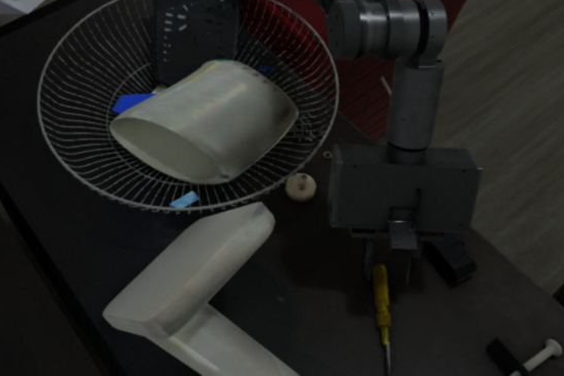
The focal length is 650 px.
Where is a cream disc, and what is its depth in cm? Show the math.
Position in the image: (295, 188)
Edges: (285, 187), (316, 187)
Apparent span = 316 - 285 = 31 px
True span: about 4.1 cm
Distance from the camera = focal length * true span / apparent span = 650 * 4.1 / 31 = 86.0 cm
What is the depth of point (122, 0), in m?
1.16
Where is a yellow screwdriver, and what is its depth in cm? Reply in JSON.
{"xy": [382, 304], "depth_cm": 78.5}
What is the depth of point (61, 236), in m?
0.87
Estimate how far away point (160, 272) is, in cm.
73.3
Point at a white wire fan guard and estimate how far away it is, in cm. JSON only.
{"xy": [39, 98], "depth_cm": 90.0}
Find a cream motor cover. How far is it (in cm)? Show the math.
Position in the image: (199, 129)
Edges: (147, 163), (277, 86)
Apparent span = sqrt((277 - 147)^2 + (163 - 86)^2) = 151 px
True span: about 21.1 cm
Distance from the camera = focal length * true span / apparent span = 650 * 21.1 / 151 = 90.8 cm
